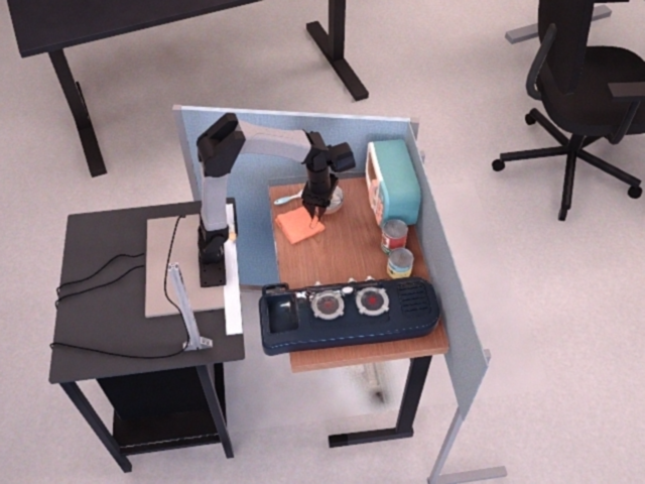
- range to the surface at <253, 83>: 11.0 feet
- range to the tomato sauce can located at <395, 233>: 5.8 feet
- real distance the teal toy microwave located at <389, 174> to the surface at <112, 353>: 2.8 feet
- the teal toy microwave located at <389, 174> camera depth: 5.9 feet
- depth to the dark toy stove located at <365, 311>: 5.4 feet
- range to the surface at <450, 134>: 10.3 feet
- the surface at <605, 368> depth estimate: 7.9 feet
